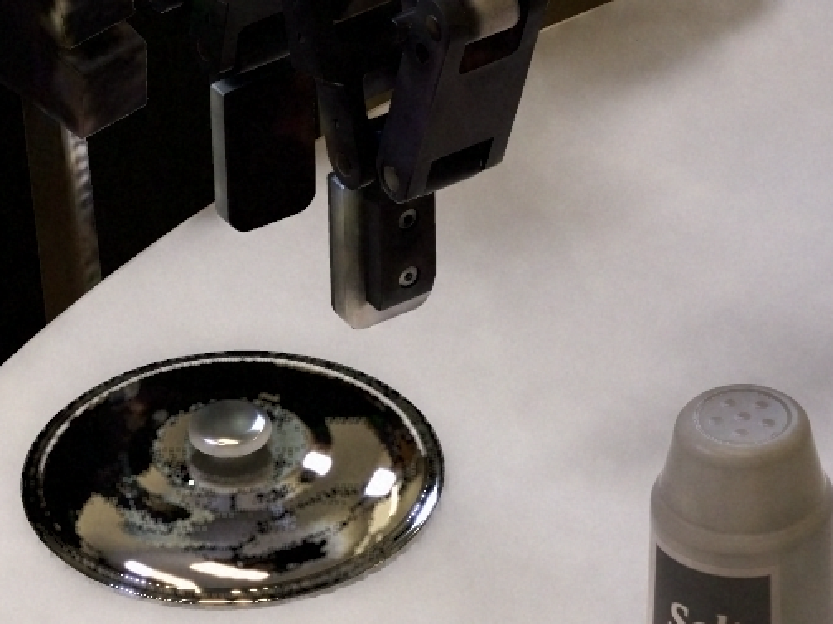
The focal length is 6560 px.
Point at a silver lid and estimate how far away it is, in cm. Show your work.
Location: (211, 454)
Edge pixels: (21, 478), (443, 478)
Apparent size = 443 - 21 = 422 px
Physical size ≈ 9.4 cm
Distance = focal length × physical size / apparent size = 6560 × 9.4 / 422 = 146.1 cm
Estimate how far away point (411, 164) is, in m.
1.311
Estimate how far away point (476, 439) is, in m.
1.474
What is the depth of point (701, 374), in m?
1.489
